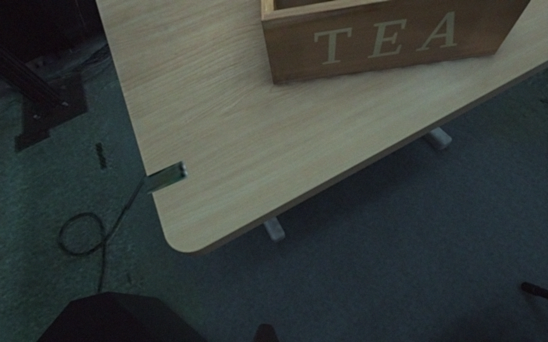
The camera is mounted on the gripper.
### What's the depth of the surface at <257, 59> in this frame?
12.6 inches

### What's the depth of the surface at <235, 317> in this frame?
29.0 inches

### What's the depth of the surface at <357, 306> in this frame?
27.9 inches

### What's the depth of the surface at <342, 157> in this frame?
9.4 inches

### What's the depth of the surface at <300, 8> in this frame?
9.1 inches

